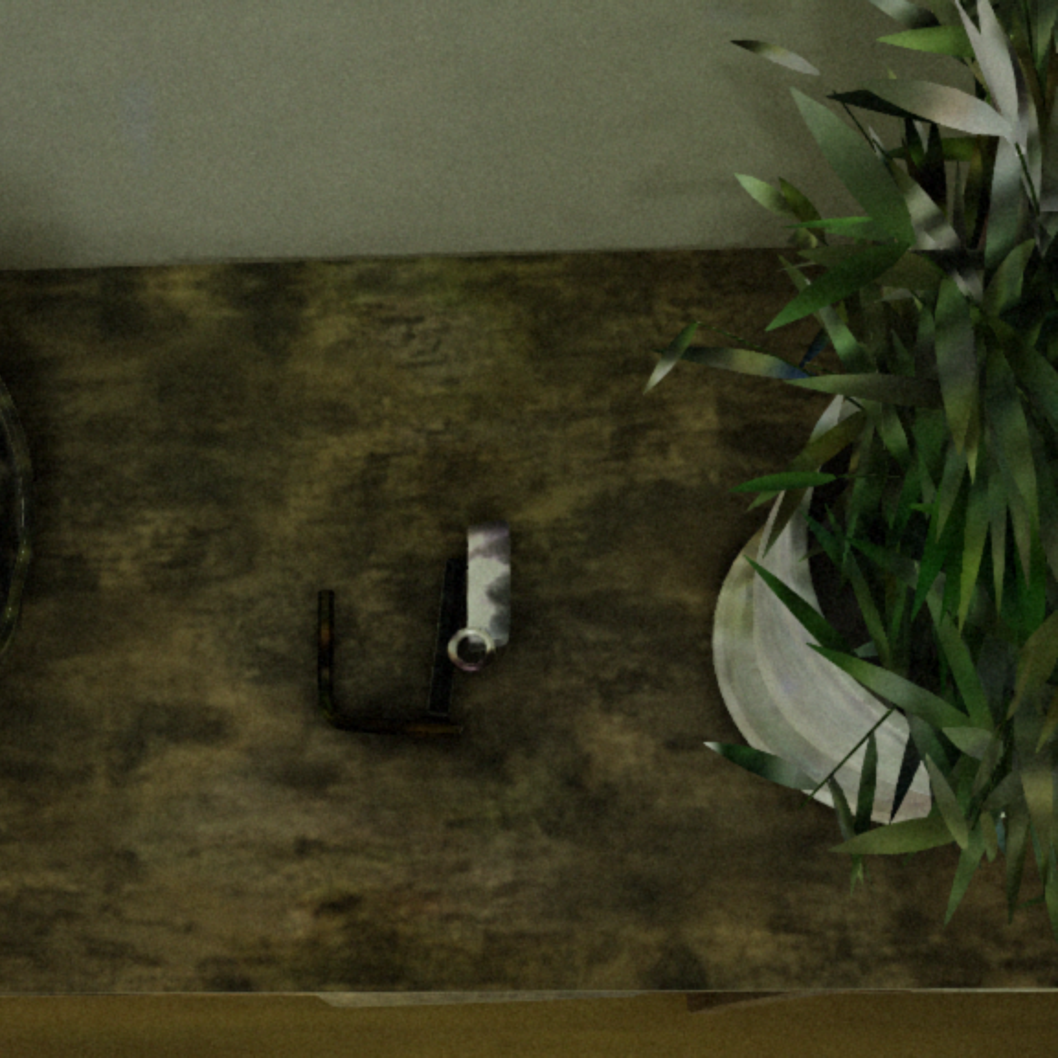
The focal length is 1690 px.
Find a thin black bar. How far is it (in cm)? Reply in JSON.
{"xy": [445, 689], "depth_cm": 75.2}
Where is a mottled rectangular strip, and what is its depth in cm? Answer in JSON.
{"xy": [491, 594], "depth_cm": 75.6}
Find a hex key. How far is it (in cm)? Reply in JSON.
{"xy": [326, 647], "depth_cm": 76.8}
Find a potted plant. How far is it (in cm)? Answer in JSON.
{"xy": [900, 539], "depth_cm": 48.1}
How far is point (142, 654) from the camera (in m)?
0.779
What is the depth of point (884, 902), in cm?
72.7
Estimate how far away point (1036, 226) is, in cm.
41.3
